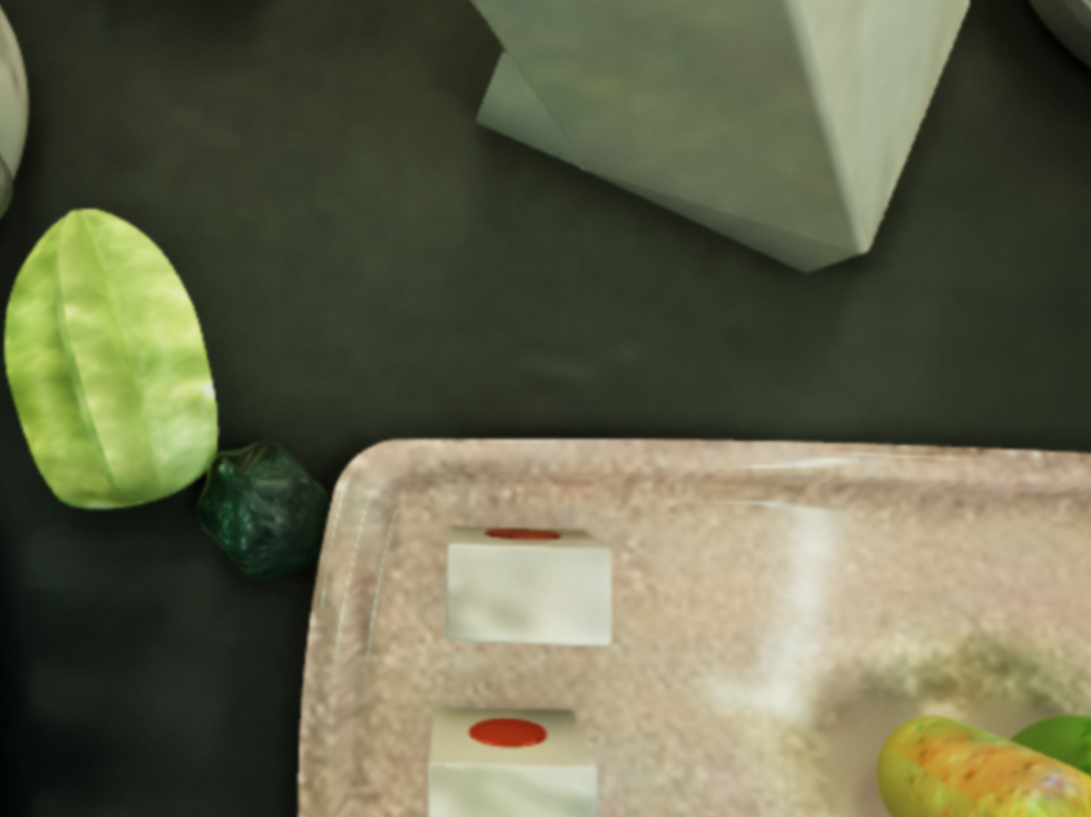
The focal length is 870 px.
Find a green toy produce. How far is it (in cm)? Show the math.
Pixel: (105, 448)
Edges: (64, 216), (146, 501)
Size in pixels = √((146 - 64)² + (501 - 216)²) = 297 px
Real size ≈ 7.1 cm
Distance from the camera = focal length × real size / size in pixels = 870 × 7.1 / 297 = 20.8 cm
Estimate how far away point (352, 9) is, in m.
0.247
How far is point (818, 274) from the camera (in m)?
0.233
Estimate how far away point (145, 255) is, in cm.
21.0
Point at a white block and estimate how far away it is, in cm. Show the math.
Pixel: (513, 815)
Edges: (428, 789), (597, 789)
Size in pixels = 597 - 428 = 169 px
Real size ≈ 3.5 cm
Distance from the camera = focal length × real size / size in pixels = 870 × 3.5 / 169 = 18.0 cm
